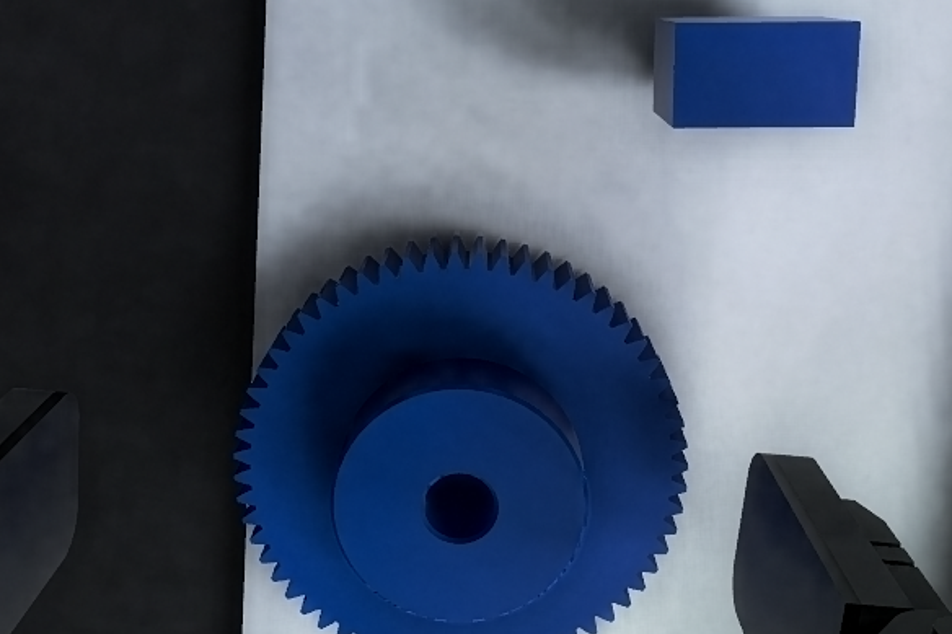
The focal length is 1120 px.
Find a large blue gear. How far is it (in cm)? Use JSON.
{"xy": [498, 440], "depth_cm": 14.3}
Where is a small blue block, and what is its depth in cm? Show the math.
Location: (793, 82)
Opposite edges: (654, 72), (857, 72)
Size in the image = 857 − 654 = 203 px
Actual size ≈ 2.4 cm
Depth = focal length × actual size ÷ size in the image = 1120 × 2.4 ÷ 203 = 13.2 cm
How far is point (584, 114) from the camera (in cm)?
15.4
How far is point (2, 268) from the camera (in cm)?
16.5
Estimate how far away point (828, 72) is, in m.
0.127
